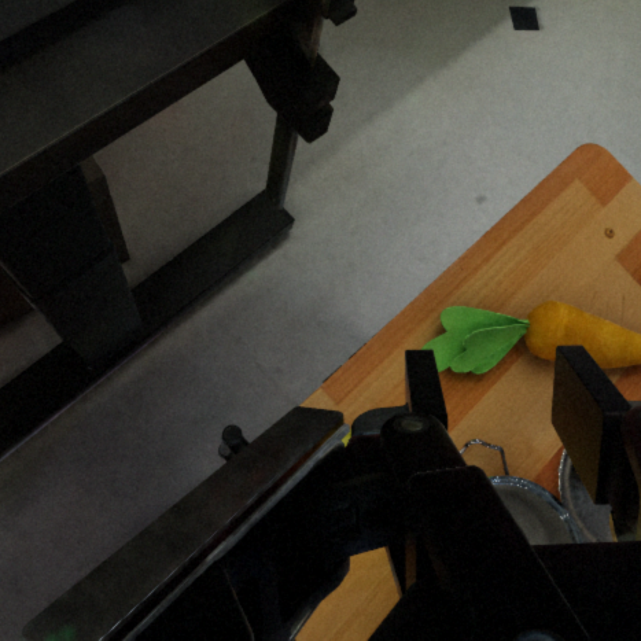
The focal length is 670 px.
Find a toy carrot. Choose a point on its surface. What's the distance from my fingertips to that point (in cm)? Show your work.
Where the fingertips would meet: at (491, 380), depth ≈ 17.0 cm
Toy carrot: at (546, 331), depth ≈ 41.9 cm
Forward = object depth − fingertip depth = 41.9 − 17.0 = 24.9 cm
Right of the fingertips ≈ 6.9 cm
Down from the fingertips ≈ -0.5 cm
Straight-line distance = √(forward² + right² + down²) = √(24.9² + 6.9² + (-0.5)²) = 25.8 cm
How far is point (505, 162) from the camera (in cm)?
118.3
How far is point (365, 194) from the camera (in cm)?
109.1
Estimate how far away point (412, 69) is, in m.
1.181
